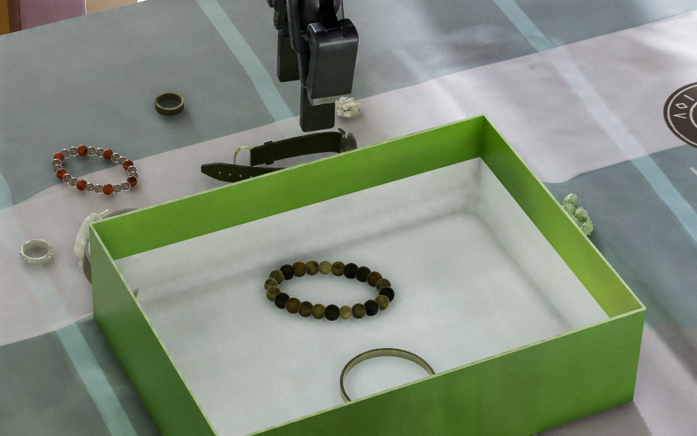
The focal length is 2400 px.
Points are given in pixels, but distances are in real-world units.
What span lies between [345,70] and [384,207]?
0.348ft

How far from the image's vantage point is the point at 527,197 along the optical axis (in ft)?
5.004

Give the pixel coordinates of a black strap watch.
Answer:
(303,144)

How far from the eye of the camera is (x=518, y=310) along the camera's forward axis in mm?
1519

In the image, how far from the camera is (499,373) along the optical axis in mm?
1394

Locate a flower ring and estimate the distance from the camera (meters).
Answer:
[350,102], 1.668 meters

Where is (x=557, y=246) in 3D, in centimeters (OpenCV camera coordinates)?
(13.1, 1.8, 150.4)

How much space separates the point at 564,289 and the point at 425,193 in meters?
0.123

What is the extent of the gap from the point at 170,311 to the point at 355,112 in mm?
235

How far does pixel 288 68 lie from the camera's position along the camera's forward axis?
1.608m

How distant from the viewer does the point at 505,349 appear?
149.2 cm

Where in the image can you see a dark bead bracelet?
(334, 312)

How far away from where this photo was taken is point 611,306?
1456 millimetres

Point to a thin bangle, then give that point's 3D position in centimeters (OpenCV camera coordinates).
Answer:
(416, 360), at (4.2, 8.8, 147.8)

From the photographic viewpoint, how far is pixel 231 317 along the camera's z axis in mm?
1507

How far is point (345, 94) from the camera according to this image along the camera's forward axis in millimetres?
1526

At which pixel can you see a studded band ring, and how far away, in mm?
[24,259], 1543 mm

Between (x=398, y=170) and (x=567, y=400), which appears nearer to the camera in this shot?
(x=567, y=400)

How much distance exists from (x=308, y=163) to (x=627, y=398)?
0.815ft

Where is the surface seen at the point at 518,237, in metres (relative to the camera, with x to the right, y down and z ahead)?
(0.110, 0.013, 1.551)
